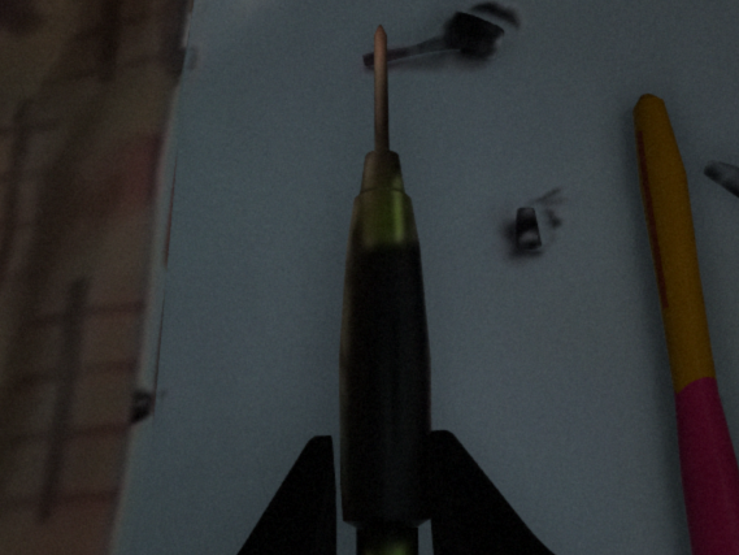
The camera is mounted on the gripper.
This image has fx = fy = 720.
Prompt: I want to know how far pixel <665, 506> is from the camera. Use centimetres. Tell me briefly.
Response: Its depth is about 15.4 centimetres.

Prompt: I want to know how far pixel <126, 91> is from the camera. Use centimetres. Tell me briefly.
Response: Its depth is about 18.3 centimetres.

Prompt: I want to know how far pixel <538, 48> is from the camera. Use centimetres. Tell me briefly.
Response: Its depth is about 18.5 centimetres.

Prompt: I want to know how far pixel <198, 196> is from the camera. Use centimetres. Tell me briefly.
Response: Its depth is about 17.5 centimetres.

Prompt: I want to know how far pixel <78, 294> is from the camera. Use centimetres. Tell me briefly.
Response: Its depth is about 16.8 centimetres.

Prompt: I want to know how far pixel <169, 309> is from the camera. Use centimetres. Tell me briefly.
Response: Its depth is about 16.7 centimetres.

